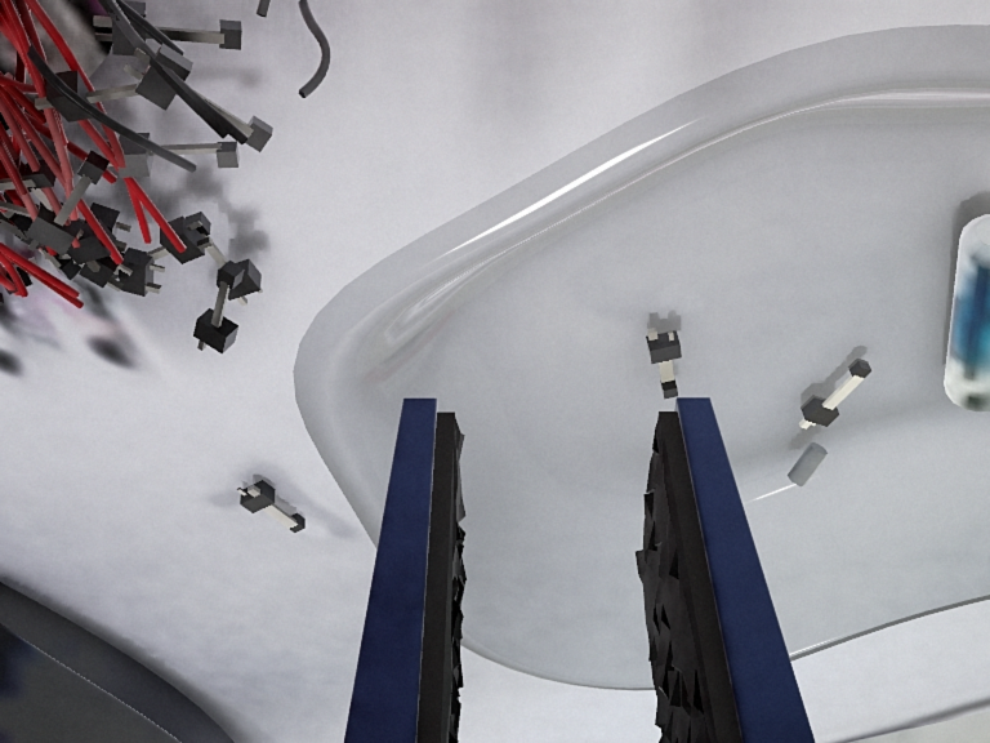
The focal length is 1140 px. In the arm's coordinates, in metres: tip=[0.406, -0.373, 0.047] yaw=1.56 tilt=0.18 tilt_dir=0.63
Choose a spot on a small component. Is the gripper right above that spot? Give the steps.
Small component: pixel (828, 413)
Spot straight below the gripper: (508, 242)
Offset right in the image ≈ 0.069 m
Offset up in the image ≈ -0.068 m
Image right, in the arm's axes = (cos(yaw), sin(yaw)) = (cos(1.56), sin(1.56)) = (0.011, 1.000)
Image up, in the arm's axes = (-sin(yaw), cos(yaw)) = (-1.000, 0.011)
Move = offset right × image right + offset up × image up = 0.069 × (0.011, 1.000) + (-0.068) × (-1.000, 0.011) = (0.069, 0.068) m
Target = tip + move = (0.406, -0.373) + (0.069, 0.068) = (0.475, -0.305) m
Distance to move = √(0.069² + 0.068²) = 0.097 m
Lined up (within 0.02 m)? 0.097 ≥ 0.02, so no
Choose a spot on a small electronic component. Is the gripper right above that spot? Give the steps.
Small electronic component: pixel (258, 492)
Spot straight below the gripper: (508, 242)
Offset right in the image ≈ -0.048 m
Offset up in the image ≈ -0.082 m
Image right, in the arm's axes = (cos(yaw), sin(yaw)) = (cos(1.56), sin(1.56)) = (0.011, 1.000)
Image up, in the arm's axes = (-sin(yaw), cos(yaw)) = (-1.000, 0.011)
Move = offset right × image right + offset up × image up = -0.048 × (0.011, 1.000) + (-0.082) × (-1.000, 0.011) = (0.081, -0.049) m
Target = tip + move = (0.406, -0.373) + (0.081, -0.049) = (0.487, -0.422) m
Distance to move = √(0.081² + (-0.049)²) = 0.095 m
Lined up (within 0.02 m)? 0.095 ≥ 0.02, so no
